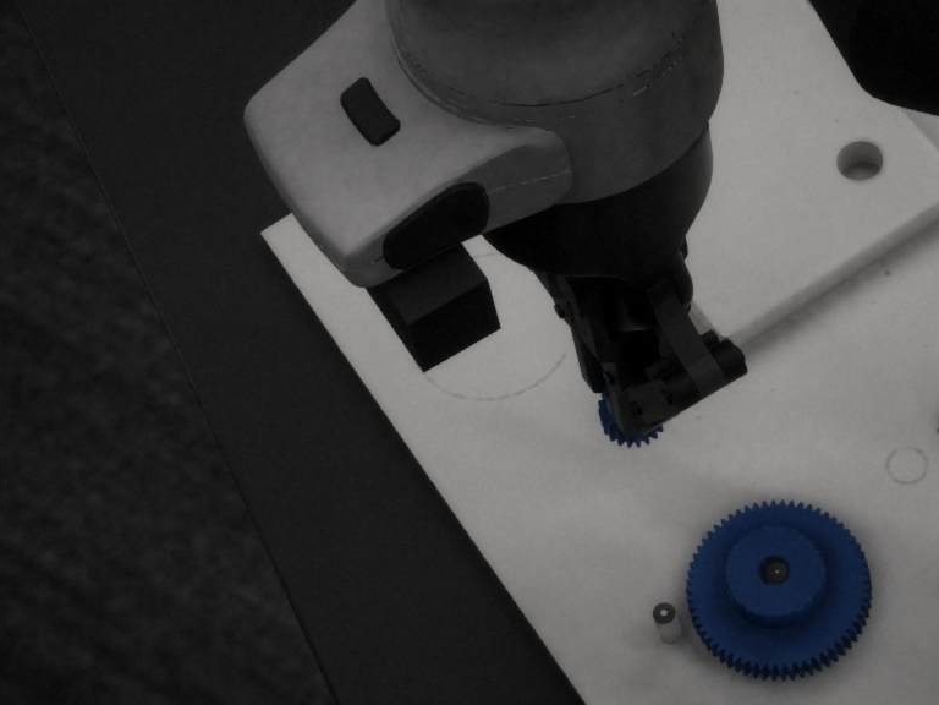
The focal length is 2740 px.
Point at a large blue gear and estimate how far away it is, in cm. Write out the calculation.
Pixel: (795, 539)
Edges: (689, 612), (869, 567)
Apparent size = √((869 − 689)² + (612 − 567)²) = 186 px
True size ≈ 6.2 cm
Distance = focal length × true size / apparent size = 2740 × 6.2 / 186 = 91.3 cm
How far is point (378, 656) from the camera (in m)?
0.950
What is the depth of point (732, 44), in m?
1.028
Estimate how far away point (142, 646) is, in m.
1.807
